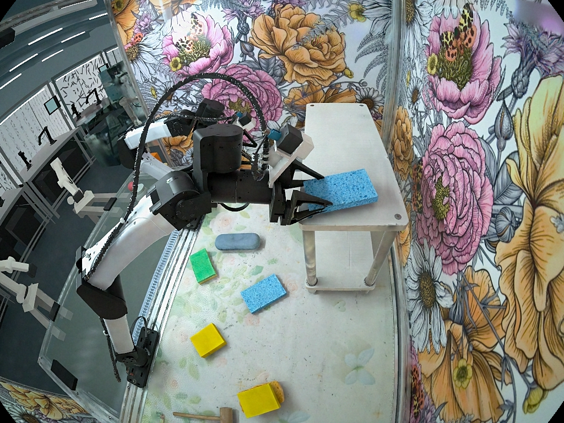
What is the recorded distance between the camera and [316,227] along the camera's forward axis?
0.394 meters

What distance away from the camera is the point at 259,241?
0.771 metres

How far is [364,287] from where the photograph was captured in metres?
0.581

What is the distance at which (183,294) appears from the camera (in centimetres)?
69.4

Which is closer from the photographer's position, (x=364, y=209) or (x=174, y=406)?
(x=364, y=209)

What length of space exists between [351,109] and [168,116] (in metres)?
0.544

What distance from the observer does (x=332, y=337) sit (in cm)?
56.2

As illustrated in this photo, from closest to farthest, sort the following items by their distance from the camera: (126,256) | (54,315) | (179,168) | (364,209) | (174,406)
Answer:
1. (126,256)
2. (364,209)
3. (174,406)
4. (54,315)
5. (179,168)

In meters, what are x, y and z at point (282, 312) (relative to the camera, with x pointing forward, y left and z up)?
(0.630, -0.001, -0.288)

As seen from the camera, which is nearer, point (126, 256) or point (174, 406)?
point (126, 256)

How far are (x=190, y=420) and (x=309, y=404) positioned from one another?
33.3 cm

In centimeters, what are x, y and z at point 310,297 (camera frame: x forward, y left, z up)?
(64.9, -8.4, -25.2)

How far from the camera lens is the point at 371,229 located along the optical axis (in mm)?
381

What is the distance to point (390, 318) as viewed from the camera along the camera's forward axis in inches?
22.42

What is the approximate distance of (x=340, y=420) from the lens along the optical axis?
40.6 centimetres

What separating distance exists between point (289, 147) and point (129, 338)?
0.558m

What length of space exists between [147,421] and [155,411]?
0.050 metres

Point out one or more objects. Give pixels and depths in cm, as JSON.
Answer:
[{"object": "green yellow cleaning sponge", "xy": [206, 267], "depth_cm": 73.0}, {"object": "blue-grey glasses case", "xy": [236, 238], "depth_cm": 77.7}, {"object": "blue cleaning sponge", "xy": [332, 189], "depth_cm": 40.4}, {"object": "yellow rectangular block", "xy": [210, 332], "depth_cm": 58.0}, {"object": "wooden mallet", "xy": [226, 414], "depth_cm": 41.8}]
